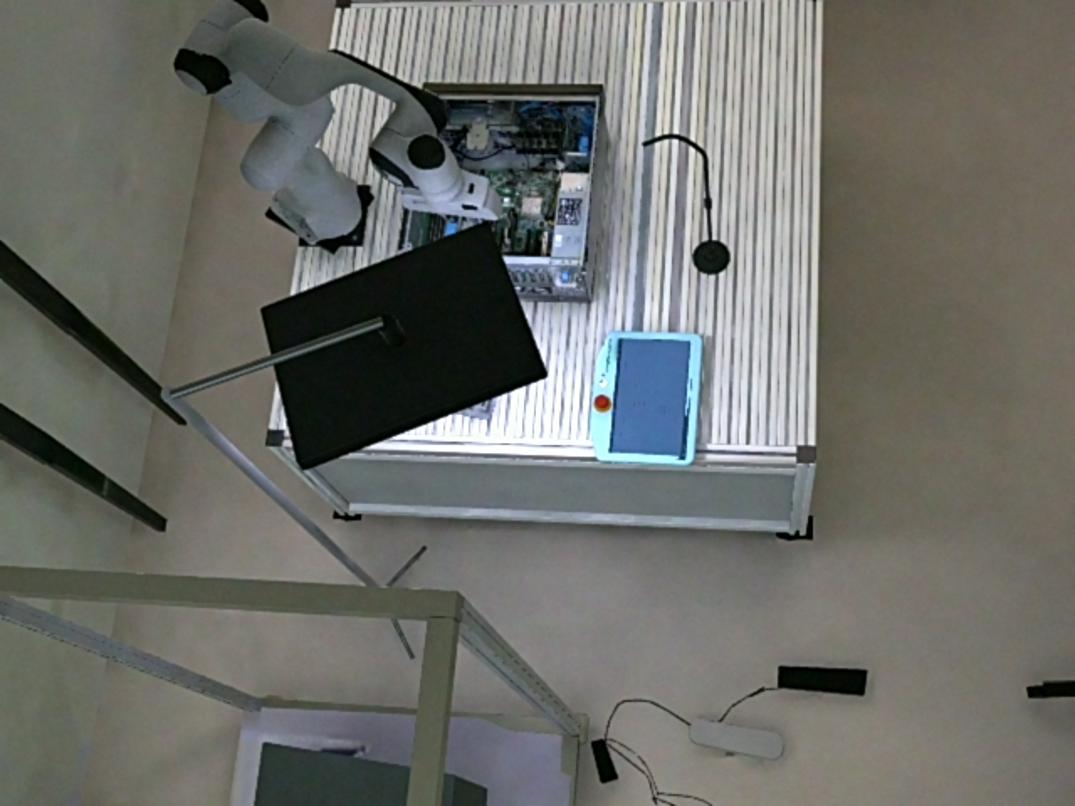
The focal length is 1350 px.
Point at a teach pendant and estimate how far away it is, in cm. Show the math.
Location: (632, 412)
Opposite edges: (640, 463), (649, 332)
Span in the image = √((649 − 640)² + (463 − 332)²) = 131 px
Physical span ≈ 29.7 cm
Depth = focal length × physical span ÷ span in the image = 1350 × 29.7 ÷ 131 = 306.1 cm
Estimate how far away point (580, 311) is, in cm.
302.2
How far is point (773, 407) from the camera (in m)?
2.879
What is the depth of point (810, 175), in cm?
306.7
